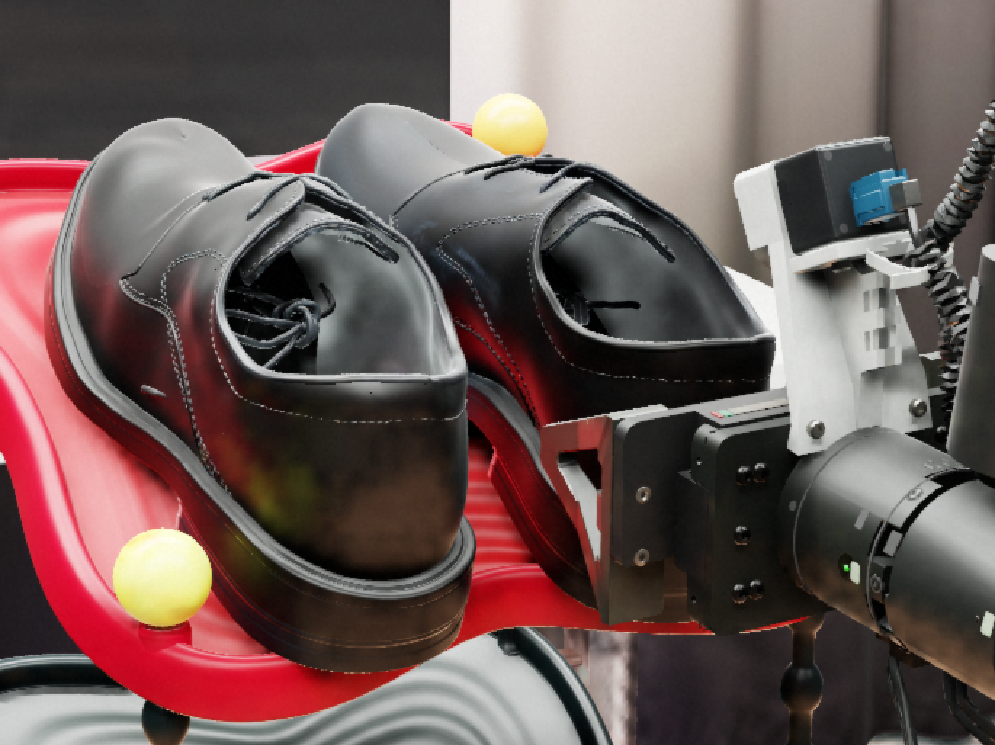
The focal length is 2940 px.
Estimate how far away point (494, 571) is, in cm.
98.9
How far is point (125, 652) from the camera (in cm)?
93.4
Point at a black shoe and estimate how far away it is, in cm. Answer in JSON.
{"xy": [225, 283], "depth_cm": 94.1}
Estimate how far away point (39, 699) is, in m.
1.186
